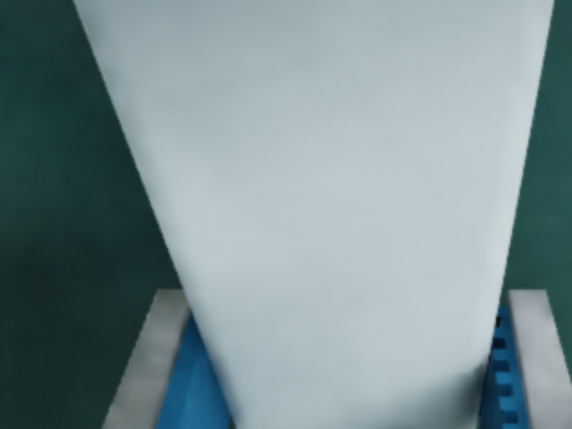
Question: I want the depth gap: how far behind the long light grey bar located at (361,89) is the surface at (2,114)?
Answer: 14.1 centimetres

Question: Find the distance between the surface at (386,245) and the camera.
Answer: 7.2 centimetres

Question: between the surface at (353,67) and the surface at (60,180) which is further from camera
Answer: the surface at (60,180)

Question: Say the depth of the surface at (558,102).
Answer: 17.1 centimetres

